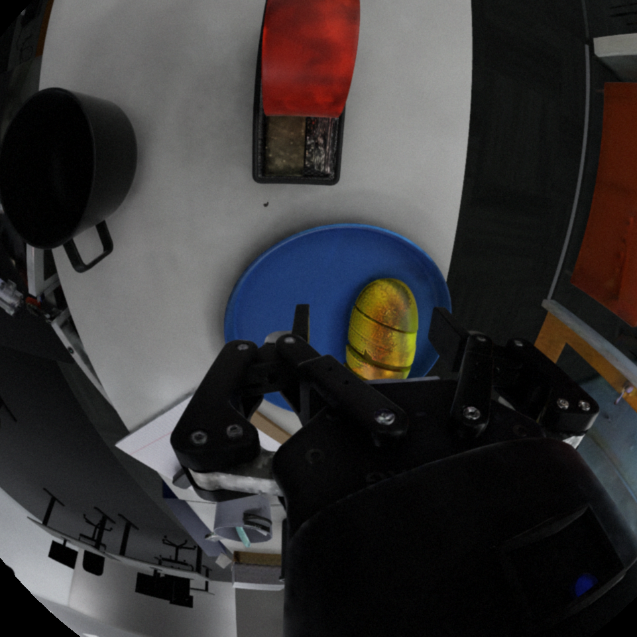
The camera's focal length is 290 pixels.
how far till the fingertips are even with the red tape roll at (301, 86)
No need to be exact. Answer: 1 cm
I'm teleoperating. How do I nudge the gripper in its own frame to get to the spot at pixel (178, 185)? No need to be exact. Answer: Left 16 cm, then up 9 cm, then forward 10 cm
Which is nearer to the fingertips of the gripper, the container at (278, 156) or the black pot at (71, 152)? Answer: The container
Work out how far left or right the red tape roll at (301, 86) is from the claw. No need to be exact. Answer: Left 4 cm
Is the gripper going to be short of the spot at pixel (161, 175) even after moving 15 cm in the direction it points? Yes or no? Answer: No
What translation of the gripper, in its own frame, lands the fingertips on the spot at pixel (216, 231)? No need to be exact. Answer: Left 13 cm, then up 4 cm, then forward 11 cm
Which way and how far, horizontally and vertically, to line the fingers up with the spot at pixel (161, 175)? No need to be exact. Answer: Left 18 cm, then up 10 cm
